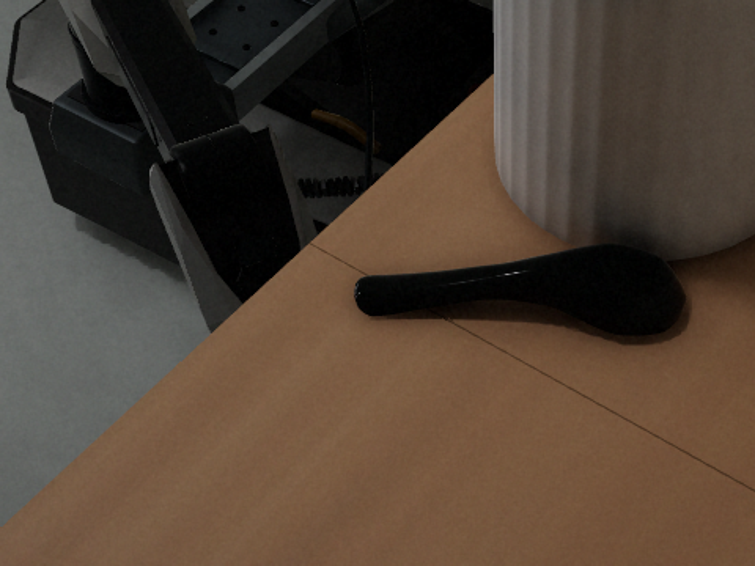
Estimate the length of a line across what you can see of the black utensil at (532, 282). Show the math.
Physical span ~ 12.2 cm
Opposite edges: (417, 273), (685, 294)
Span in the image = sqrt((685 - 417)**2 + (294 - 273)**2) = 269 px
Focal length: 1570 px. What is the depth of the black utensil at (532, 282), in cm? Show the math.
Distance from the camera = focal length * physical span / span in the image = 1570 * 12.2 / 269 = 71.2 cm
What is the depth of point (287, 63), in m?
1.433
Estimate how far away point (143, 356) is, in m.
1.717
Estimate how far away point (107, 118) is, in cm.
129.6
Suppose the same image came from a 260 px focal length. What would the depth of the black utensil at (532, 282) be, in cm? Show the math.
Distance from the camera = focal length * physical span / span in the image = 260 * 12.2 / 269 = 11.8 cm
